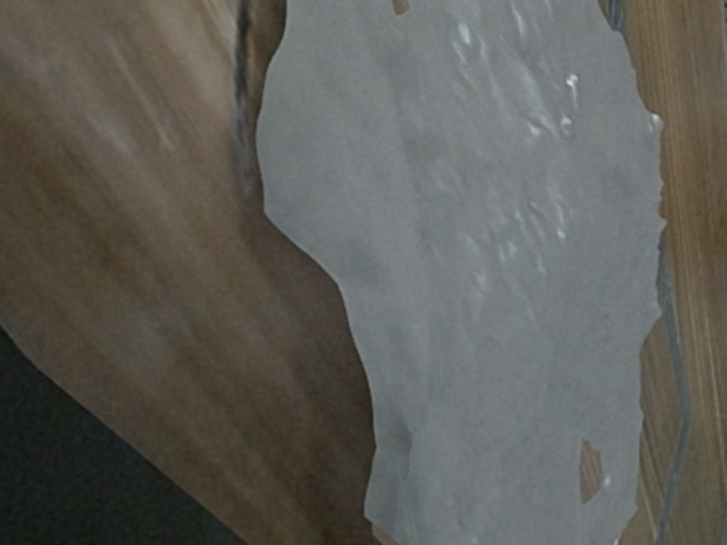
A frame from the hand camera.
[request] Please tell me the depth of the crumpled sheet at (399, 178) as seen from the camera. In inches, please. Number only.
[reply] 6.5
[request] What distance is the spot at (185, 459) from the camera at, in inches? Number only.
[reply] 5.1
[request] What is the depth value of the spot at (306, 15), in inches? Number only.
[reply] 5.0
